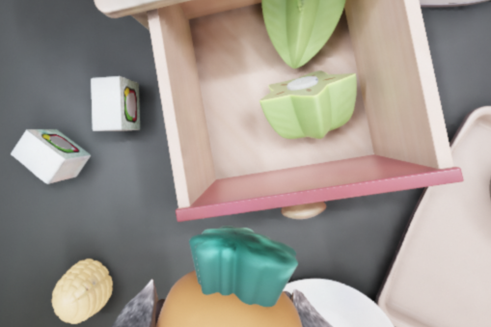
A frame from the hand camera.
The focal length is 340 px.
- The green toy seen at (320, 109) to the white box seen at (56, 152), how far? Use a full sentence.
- From the green toy seen at (320, 109) to the white box seen at (56, 152) it is 0.174 m.
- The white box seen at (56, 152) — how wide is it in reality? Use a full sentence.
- The width of the white box seen at (56, 152) is 0.050 m.
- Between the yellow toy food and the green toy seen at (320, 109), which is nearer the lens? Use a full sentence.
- Of the two, the green toy seen at (320, 109) and the yellow toy food, the one nearest the camera is the green toy.
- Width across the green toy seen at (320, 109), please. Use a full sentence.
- A grasp on the green toy seen at (320, 109) requires a jaw opening of about 0.053 m.
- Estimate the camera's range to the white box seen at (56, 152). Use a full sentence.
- From the lens, the white box seen at (56, 152) is about 0.230 m away.
